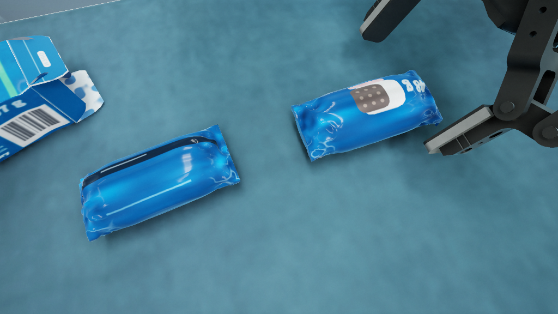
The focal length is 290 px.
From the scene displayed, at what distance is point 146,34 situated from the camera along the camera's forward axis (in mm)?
273

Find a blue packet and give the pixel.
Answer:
(359, 120)

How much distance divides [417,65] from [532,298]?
7.24 inches

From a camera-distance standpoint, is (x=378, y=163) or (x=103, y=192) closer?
(x=103, y=192)

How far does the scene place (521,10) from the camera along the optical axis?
0.413ft

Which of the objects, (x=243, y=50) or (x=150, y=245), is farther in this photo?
(x=243, y=50)

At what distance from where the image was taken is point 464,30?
26.4 centimetres

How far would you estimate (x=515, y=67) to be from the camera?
12.7 centimetres

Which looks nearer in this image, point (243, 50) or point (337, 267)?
point (337, 267)

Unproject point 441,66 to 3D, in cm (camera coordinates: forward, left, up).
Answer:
(24.9, -13.9, 7.7)

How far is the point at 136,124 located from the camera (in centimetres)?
23.4

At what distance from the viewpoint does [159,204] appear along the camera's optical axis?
6.99 inches

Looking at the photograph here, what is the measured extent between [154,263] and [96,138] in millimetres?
112

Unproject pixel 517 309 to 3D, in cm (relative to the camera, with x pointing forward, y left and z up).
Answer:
(17.5, -14.4, -9.2)

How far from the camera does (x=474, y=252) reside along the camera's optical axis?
188 mm

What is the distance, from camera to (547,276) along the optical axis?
0.181 metres

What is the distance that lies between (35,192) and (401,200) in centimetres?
26.5

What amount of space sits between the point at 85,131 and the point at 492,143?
0.317 metres
